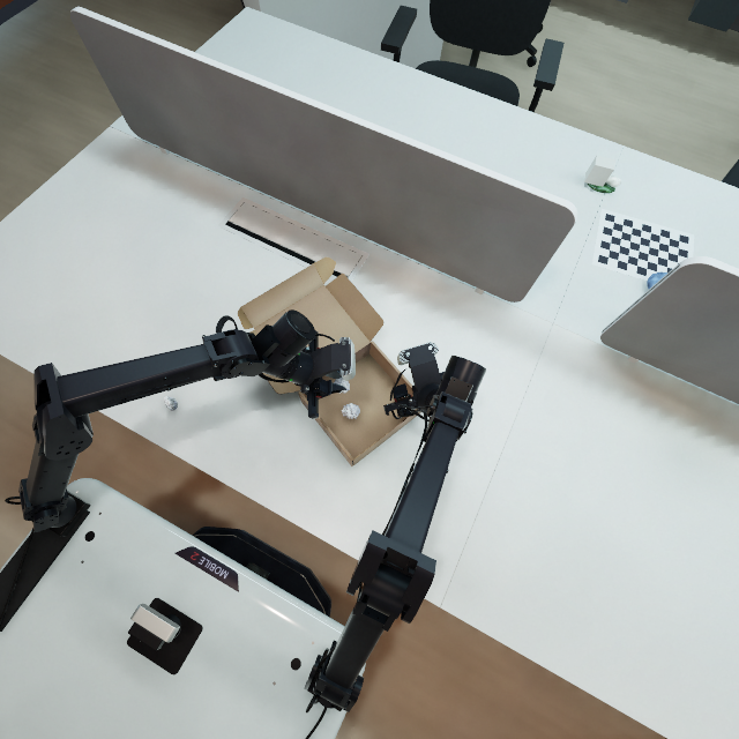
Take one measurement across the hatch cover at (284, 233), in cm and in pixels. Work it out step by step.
Real span ~ 37.2 cm
Edge pixels: (235, 211), (355, 266)
Apparent span = sqrt((355 - 235)**2 + (266 - 211)**2) = 132 px
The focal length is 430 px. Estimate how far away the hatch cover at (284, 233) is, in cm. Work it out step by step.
Depth = focal length * real span / apparent span = 430 * 37.2 / 132 = 121.2 cm
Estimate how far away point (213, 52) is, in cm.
143.5
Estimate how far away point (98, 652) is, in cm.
76.2
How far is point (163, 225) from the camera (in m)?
1.142
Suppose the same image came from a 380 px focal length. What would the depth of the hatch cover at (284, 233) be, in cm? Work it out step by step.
Depth = focal length * real span / apparent span = 380 * 37.2 / 132 = 107.1 cm
